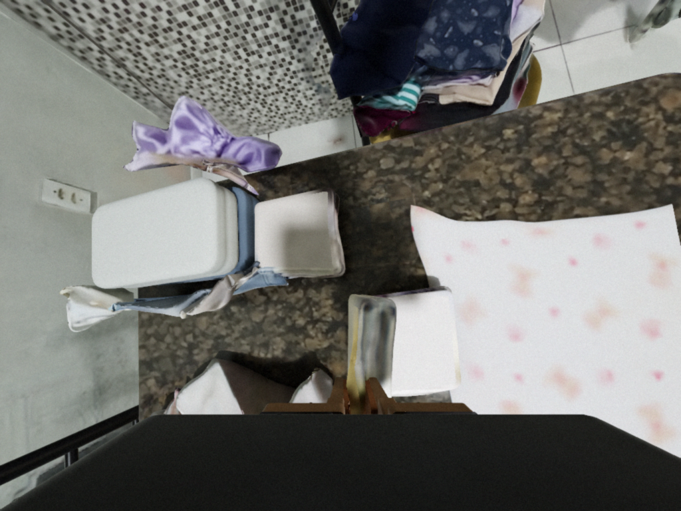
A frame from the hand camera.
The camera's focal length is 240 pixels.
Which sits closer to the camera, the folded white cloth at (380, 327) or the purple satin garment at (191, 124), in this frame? the folded white cloth
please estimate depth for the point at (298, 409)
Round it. roughly 8 centimetres
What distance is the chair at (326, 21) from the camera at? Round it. roughly 40 centimetres
